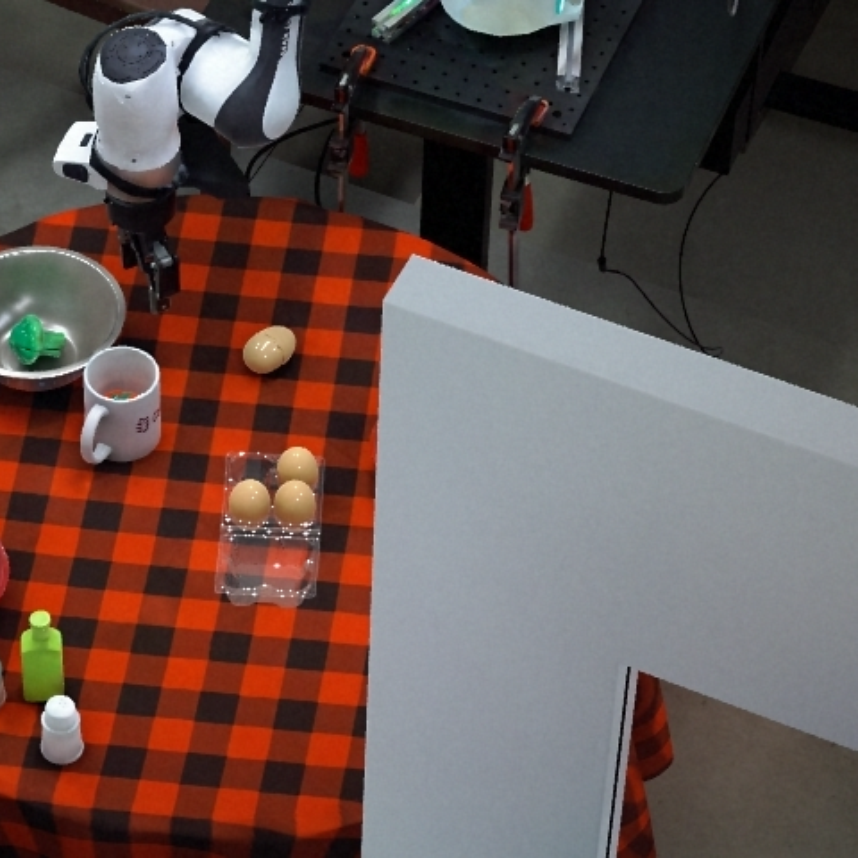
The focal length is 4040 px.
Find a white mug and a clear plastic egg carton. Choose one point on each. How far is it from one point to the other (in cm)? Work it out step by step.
White mug: pixel (102, 437), depth ≈ 434.4 cm
Clear plastic egg carton: pixel (265, 565), depth ≈ 426.2 cm
Difference in the image plane ≈ 22.2 cm
Depth difference = 434.4 − 426.2 = 8.2 cm
Straight-line distance = √(difference in the image plane² + depth difference²) = √(22.2² + 8.2²) = 23.7 cm
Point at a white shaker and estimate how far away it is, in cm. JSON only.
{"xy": [65, 742], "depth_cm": 407.0}
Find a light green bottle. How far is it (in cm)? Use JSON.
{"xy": [49, 651], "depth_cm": 408.4}
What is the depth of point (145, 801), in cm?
406.2
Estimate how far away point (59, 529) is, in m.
4.303
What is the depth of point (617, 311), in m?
5.546
